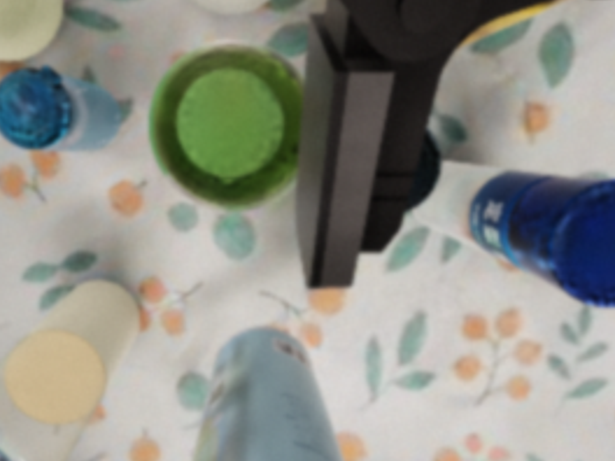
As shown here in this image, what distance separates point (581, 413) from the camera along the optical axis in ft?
1.34

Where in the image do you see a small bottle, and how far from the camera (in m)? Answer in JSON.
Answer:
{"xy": [103, 126], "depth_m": 0.279}

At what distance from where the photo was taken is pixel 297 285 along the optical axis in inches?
14.06

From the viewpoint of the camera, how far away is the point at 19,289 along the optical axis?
1.080 feet

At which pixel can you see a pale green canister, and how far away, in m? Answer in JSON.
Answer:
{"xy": [19, 8], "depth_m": 0.245}

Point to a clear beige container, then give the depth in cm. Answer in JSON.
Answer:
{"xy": [61, 352], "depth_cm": 23.4}

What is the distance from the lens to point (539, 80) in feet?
1.16

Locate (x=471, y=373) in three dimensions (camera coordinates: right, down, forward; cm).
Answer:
(11.8, 10.5, 38.9)

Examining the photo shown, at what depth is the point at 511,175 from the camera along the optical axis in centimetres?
25.0

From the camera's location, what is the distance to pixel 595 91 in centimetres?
36.0

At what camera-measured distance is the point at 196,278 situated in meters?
0.35

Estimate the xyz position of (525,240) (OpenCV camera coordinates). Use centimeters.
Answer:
(8.7, 0.3, 21.3)

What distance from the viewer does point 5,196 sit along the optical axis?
0.32 m
